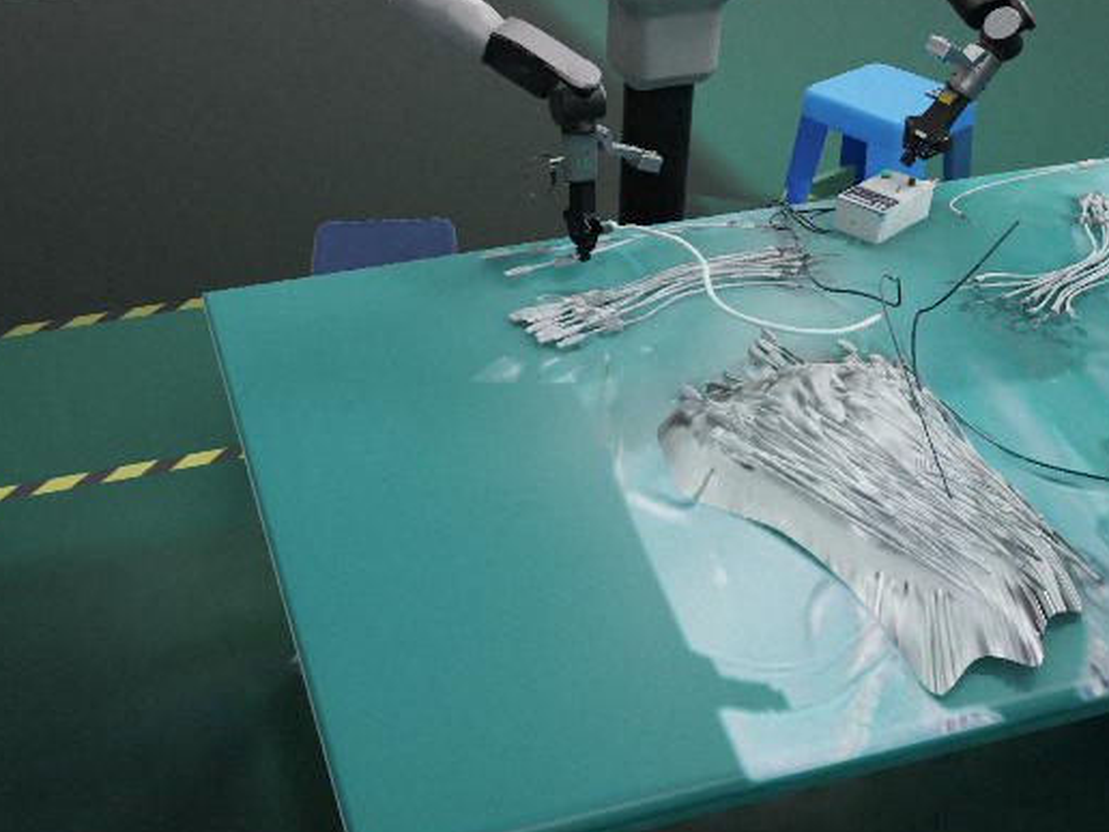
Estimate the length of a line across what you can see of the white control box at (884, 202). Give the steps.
Actual span ≈ 10.8 cm
Endpoints: (872, 178), (900, 231)
Span in pixels = √((900 - 872)² + (231 - 178)²) = 60 px
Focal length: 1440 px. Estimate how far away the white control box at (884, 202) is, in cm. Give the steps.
Depth = focal length × actual span / span in pixels = 1440 × 10.8 / 60 = 259.2 cm
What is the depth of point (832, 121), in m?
3.664
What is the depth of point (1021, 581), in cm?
163.8
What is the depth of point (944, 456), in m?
1.830
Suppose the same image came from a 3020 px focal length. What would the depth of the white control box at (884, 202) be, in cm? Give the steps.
Depth = focal length × actual span / span in pixels = 3020 × 10.8 / 60 = 543.6 cm
